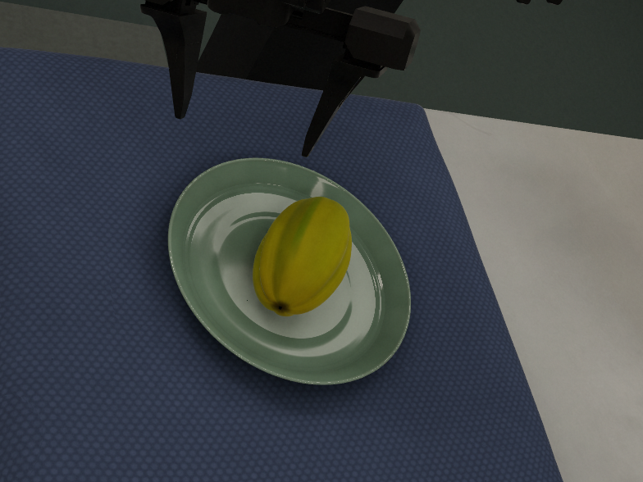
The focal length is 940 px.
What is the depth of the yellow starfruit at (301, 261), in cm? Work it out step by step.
True span ≈ 9.6 cm
Endpoints: (275, 313), (332, 200)
Span in the image = √((332 - 275)² + (313 - 200)²) = 127 px
Distance = focal length · true span / span in the image = 940 · 9.6 / 127 = 71.1 cm
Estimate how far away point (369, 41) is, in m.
0.561
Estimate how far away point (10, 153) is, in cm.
69.2
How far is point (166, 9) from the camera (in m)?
0.597
